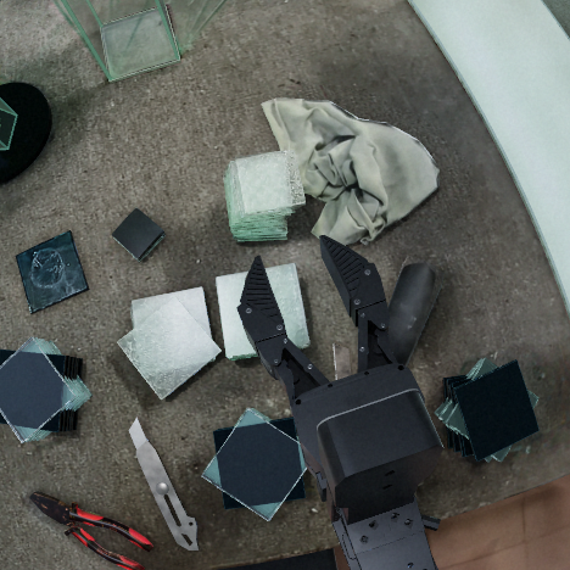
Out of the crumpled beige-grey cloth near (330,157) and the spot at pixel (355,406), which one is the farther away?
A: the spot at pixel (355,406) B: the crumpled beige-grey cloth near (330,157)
B

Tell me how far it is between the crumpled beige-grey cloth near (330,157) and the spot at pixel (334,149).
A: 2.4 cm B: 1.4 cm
B

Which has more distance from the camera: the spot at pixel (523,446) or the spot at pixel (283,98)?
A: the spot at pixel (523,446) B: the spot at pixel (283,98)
B

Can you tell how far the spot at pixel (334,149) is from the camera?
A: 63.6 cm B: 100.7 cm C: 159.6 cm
A

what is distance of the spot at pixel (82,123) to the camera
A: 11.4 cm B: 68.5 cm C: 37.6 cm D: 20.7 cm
B

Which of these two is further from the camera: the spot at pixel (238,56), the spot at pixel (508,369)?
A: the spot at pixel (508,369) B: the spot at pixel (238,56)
B

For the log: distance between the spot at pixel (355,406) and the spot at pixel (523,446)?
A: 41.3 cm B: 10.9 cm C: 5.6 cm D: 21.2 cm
A

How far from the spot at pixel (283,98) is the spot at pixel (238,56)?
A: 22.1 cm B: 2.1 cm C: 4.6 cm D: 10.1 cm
D

